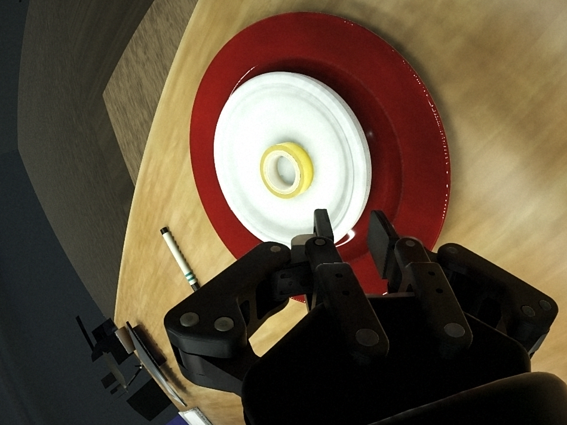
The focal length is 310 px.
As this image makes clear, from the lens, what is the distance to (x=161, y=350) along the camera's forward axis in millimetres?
742

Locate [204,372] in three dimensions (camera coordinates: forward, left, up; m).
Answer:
(0.079, 0.023, -0.047)

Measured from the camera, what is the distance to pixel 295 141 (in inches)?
9.61

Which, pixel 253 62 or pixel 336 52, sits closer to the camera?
pixel 336 52

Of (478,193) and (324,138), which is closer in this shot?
(478,193)

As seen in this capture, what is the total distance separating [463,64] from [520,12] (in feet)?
0.190

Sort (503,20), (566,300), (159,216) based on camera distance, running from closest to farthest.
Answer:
(503,20) → (566,300) → (159,216)

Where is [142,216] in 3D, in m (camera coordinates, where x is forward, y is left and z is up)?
(0.505, 0.250, -0.007)

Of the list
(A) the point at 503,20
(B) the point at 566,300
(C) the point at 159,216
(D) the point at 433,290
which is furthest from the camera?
(C) the point at 159,216

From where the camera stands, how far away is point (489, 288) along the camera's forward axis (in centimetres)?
9.6

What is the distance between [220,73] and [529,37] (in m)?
0.254

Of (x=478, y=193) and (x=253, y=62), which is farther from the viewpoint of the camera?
(x=253, y=62)

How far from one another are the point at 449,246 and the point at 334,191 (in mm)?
128

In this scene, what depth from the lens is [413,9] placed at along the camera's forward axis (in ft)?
0.545

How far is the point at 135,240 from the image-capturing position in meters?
0.565

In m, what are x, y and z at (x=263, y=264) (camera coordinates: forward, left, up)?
(0.108, 0.007, -0.018)

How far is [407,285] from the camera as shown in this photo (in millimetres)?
100

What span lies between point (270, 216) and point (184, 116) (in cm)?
17.0

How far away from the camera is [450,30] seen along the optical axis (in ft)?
0.517

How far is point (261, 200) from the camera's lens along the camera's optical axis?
0.947ft

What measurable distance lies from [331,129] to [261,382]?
0.190 m

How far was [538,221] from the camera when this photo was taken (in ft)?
0.530

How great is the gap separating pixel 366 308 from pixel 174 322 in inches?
2.06
